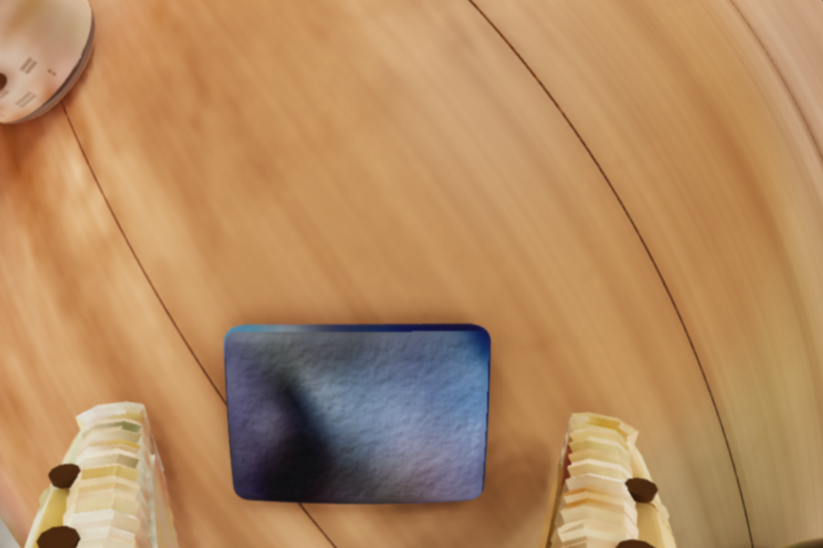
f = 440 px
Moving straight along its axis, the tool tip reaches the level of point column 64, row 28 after 3.3 cm.
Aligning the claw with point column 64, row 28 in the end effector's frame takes 10.8 cm to the left and 13.5 cm up.
